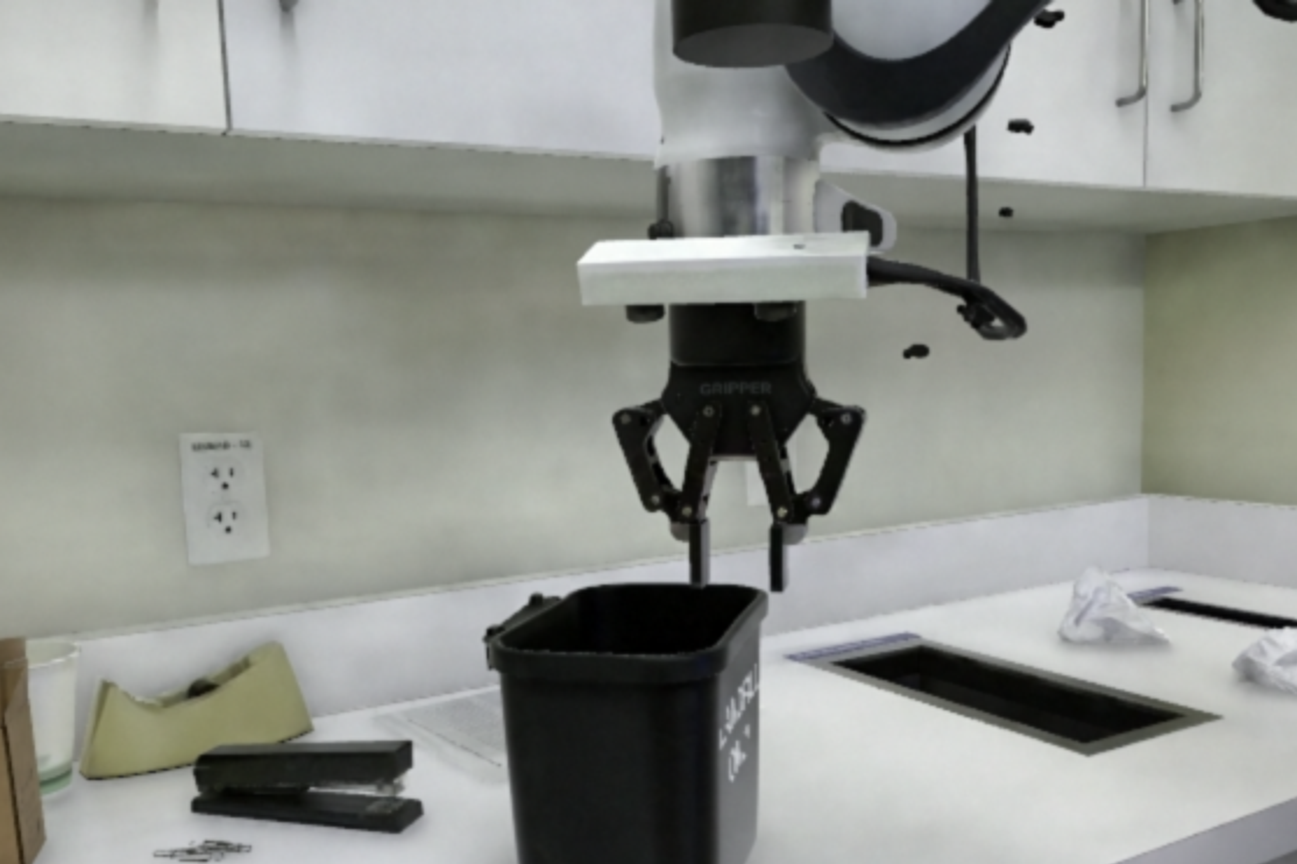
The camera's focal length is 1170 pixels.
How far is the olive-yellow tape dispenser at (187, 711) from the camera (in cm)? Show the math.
Actual span ≈ 16.9 cm
Edges: (86, 732), (299, 689)
Apparent span = √((299 - 86)² + (732 - 689)²) = 217 px
Depth = focal length · actual span / apparent span = 1170 · 16.9 / 217 = 91.1 cm
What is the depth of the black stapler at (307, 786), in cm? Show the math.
Actual span ≈ 5.4 cm
Edges: (307, 743), (307, 823)
Apparent span = 823 - 743 = 80 px
Depth = focal length · actual span / apparent span = 1170 · 5.4 / 80 = 79.0 cm
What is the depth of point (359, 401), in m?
1.092
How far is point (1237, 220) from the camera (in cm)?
147.1
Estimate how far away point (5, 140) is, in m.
0.721
